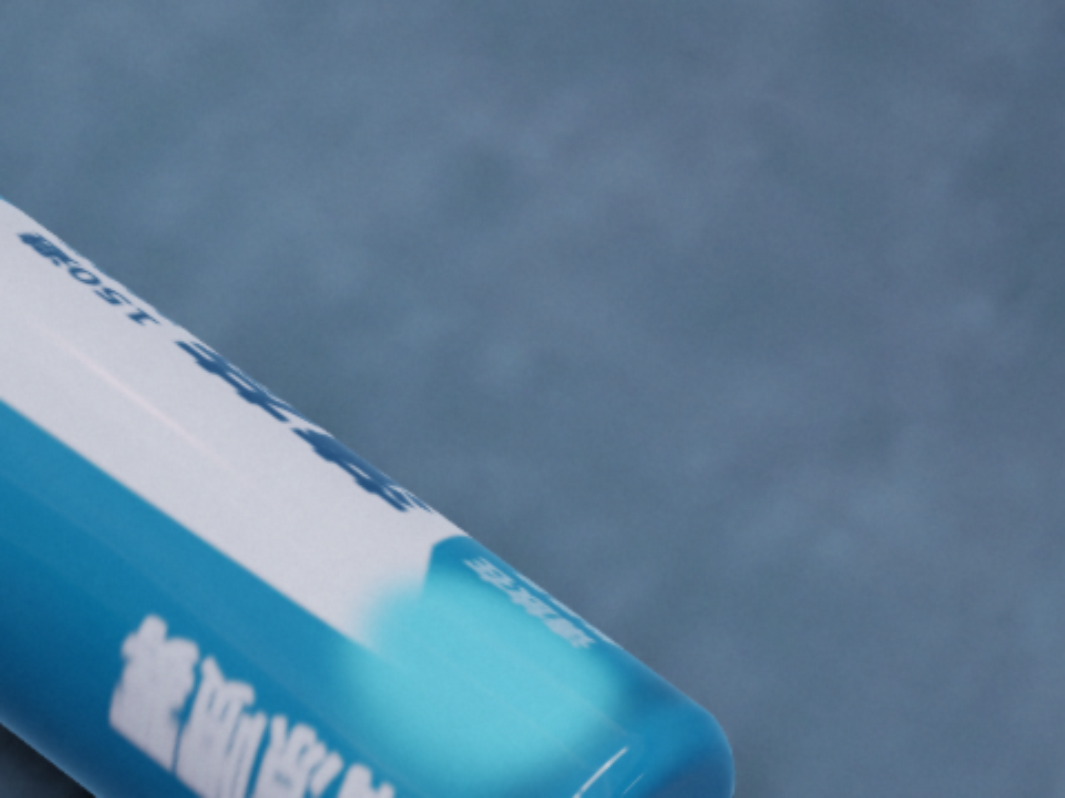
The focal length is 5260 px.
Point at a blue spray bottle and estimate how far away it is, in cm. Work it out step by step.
Pixel: (311, 581)
Edges: (68, 773), (320, 427)
Apparent span = √((320 − 68)² + (773 − 427)²) = 428 px
True span ≈ 4.3 cm
Depth = focal length × true span ÷ apparent span = 5260 × 4.3 ÷ 428 = 52.8 cm
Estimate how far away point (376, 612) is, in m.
0.51
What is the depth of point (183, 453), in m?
0.52
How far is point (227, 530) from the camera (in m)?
0.52
